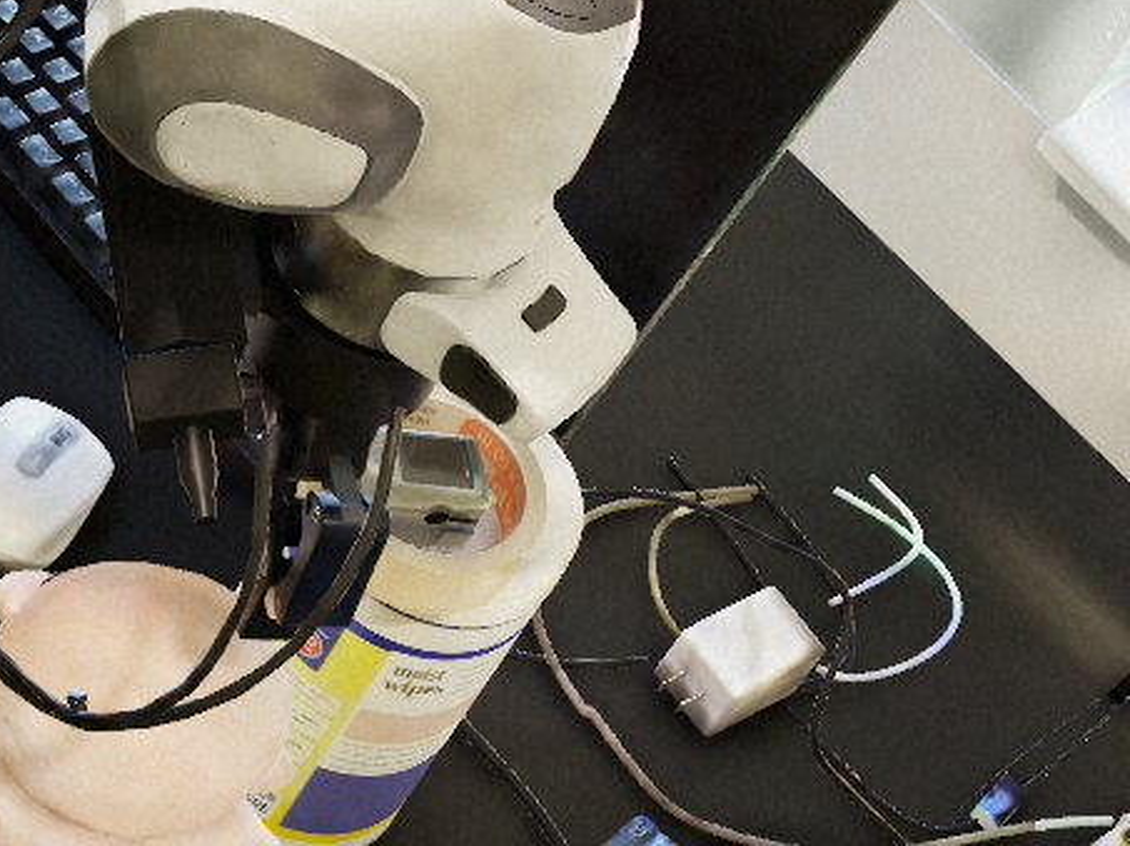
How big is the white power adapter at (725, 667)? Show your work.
Actual size ~ 6.8 cm
Edges: (672, 696), (805, 626)
Size in pixels = sqrt((805 - 672)**2 + (696 - 626)**2) = 150 px
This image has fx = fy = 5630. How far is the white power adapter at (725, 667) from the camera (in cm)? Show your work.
Depth = focal length * actual size / size in pixels = 5630 * 6.8 / 150 = 255.2 cm
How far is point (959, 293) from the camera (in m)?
2.881
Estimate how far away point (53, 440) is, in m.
2.435
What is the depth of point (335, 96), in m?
1.843
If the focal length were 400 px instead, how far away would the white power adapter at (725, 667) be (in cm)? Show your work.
Depth = focal length * actual size / size in pixels = 400 * 6.8 / 150 = 18.1 cm
